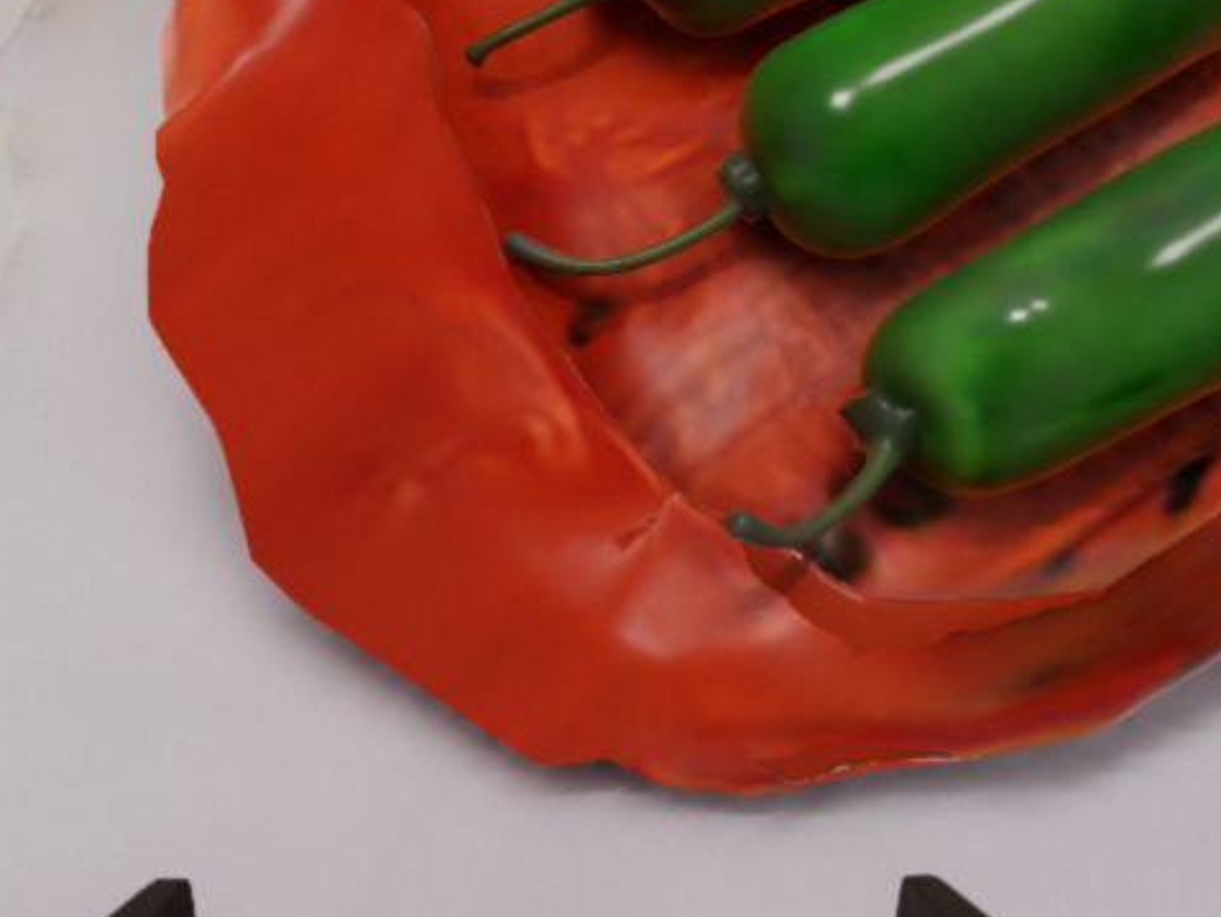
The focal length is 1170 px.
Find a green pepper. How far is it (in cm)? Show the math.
Position in the image: (1084, 363)
Edges: (1026, 230), (1130, 433)
Apparent size = sqrt((1130 - 1026)**2 + (433 - 230)**2) = 228 px
Real size ~ 3.4 cm
Distance = focal length * real size / apparent size = 1170 * 3.4 / 228 = 17.4 cm
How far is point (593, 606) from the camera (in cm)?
17.6
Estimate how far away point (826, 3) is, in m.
0.23
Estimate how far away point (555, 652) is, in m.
0.18
